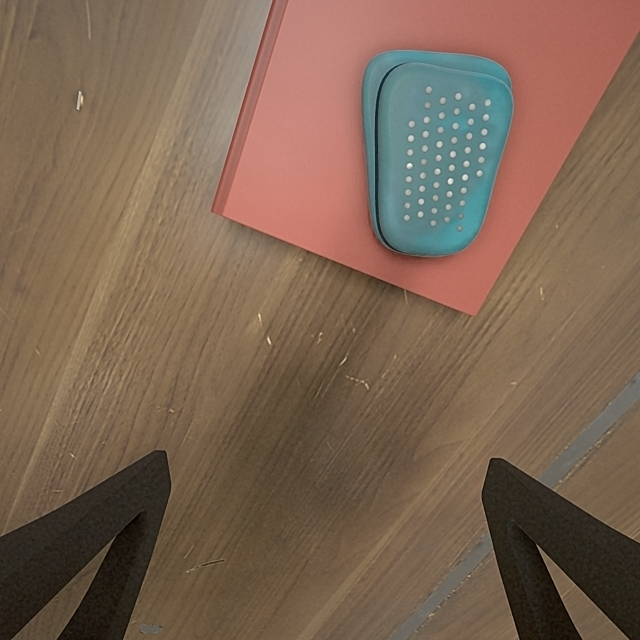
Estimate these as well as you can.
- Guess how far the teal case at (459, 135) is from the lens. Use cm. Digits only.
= 17.5
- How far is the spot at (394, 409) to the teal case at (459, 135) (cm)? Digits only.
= 18.8
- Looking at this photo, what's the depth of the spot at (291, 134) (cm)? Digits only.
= 19.7
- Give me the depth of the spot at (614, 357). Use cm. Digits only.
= 27.7
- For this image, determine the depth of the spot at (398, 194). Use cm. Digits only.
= 18.4
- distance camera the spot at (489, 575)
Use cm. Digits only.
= 35.3
